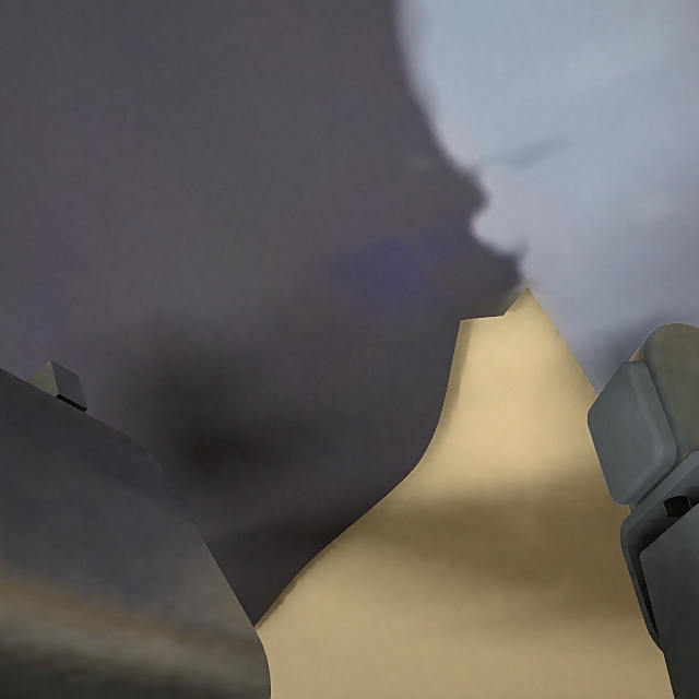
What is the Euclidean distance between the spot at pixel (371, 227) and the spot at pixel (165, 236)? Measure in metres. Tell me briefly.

Somewhere around 0.046 m.

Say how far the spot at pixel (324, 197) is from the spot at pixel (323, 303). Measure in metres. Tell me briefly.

Estimated: 0.025 m.

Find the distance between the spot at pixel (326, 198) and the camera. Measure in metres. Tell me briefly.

Depth: 0.177 m.

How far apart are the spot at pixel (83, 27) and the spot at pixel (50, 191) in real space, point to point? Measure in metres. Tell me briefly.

Straight line: 0.038 m.

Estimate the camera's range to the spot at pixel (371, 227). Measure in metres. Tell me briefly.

0.179 m, roughly.

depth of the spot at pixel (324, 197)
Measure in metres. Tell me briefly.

Roughly 0.177 m.

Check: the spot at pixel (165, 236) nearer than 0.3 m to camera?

yes

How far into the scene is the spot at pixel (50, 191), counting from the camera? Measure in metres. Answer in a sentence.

That's 0.185 m.

